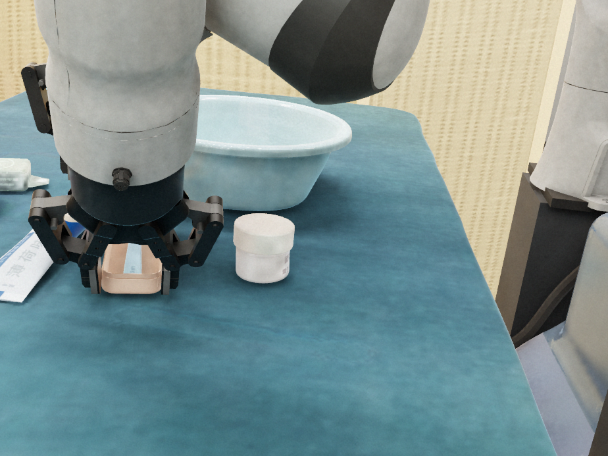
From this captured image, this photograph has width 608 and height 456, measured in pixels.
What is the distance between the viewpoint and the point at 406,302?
0.63 metres

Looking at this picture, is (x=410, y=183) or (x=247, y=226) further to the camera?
(x=410, y=183)

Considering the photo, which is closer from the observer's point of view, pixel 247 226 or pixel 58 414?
pixel 58 414

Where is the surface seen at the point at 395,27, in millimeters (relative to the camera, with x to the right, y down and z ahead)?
(47, -104, 372)

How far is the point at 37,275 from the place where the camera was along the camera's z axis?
58.8 cm

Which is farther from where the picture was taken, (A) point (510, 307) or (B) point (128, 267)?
(A) point (510, 307)

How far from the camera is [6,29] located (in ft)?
5.65

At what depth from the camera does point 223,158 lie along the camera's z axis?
744 millimetres

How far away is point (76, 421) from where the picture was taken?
434mm

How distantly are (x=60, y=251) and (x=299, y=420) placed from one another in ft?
0.71

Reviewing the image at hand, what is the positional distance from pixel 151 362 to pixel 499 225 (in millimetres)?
1595

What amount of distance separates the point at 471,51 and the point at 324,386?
1.46m

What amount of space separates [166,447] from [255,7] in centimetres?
25.5

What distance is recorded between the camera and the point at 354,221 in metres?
0.80

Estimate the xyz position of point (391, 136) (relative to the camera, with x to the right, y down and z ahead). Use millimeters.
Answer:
(146, -152, 1196)

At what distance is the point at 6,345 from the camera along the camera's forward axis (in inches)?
19.83

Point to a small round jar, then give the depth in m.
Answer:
(258, 272), 0.627 m

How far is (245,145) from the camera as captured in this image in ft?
2.39
